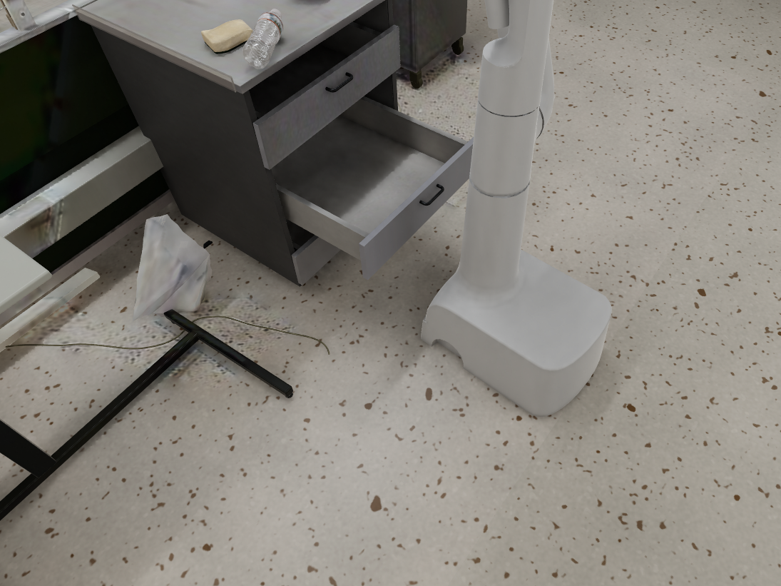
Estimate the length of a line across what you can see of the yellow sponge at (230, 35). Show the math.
Physical span ≈ 11.8 cm
Edge pixels: (206, 44), (250, 28)
Span in the image = sqrt((250 - 206)^2 + (44 - 28)^2) = 47 px
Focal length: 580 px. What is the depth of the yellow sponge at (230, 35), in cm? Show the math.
Distance from the camera = focal length * physical span / span in the image = 580 * 11.8 / 47 = 145.6 cm
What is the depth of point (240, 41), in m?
1.458
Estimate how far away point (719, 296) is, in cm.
201.4
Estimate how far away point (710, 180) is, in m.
2.349
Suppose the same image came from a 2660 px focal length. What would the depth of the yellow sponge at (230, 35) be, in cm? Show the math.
Distance from the camera = focal length * physical span / span in the image = 2660 * 11.8 / 47 = 667.8 cm
